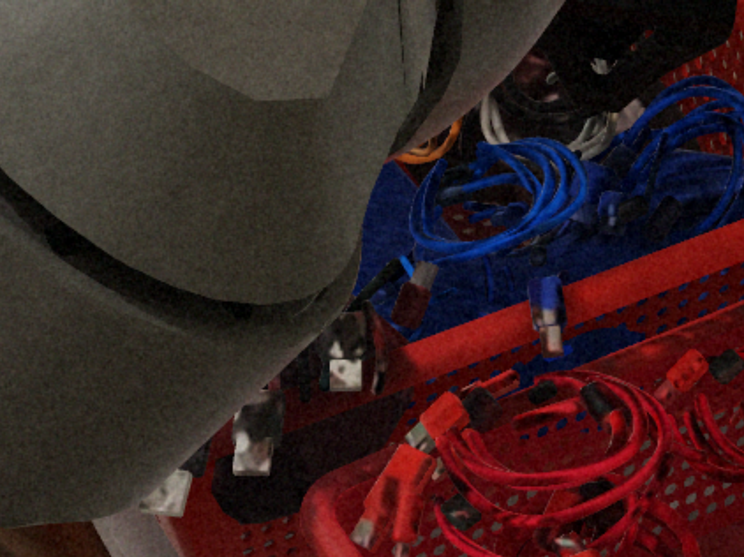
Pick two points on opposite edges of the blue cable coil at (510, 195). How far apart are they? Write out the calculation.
Real size ~ 5.9 cm
Edges: (409, 215), (588, 181)
Size in pixels = sqrt((588 - 409)**2 + (215 - 181)**2) = 182 px
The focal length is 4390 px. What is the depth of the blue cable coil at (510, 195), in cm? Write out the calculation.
Depth = focal length * real size / size in pixels = 4390 * 5.9 / 182 = 142.3 cm
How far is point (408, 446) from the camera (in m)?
1.330
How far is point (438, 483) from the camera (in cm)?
134.8
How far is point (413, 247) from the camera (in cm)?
143.2
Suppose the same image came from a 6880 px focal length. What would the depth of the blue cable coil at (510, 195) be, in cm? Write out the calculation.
Depth = focal length * real size / size in pixels = 6880 * 5.9 / 182 = 223.0 cm
